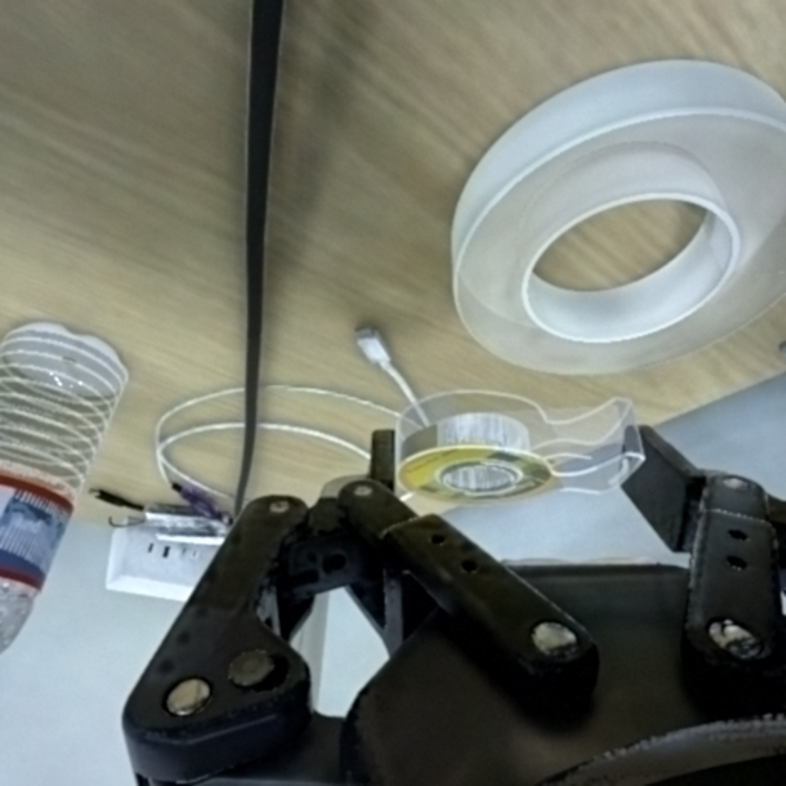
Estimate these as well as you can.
Query: find the forward offset of the silver-grey block @ (220,527) from the fingertips along the approach axis
Tell me briefly.
Result: Something like 27.7 cm.
Query: If the gripper were to line up with the silver-grey block @ (220,527), would it shift left or right? Tell me briefly.
Result: Left for the silver-grey block @ (220,527).
Query: What translation, sideways and vertical only, points the jaws at the purple connector? Answer in a sentence.
Result: Translate 21.6 cm to the left and 18.1 cm down.
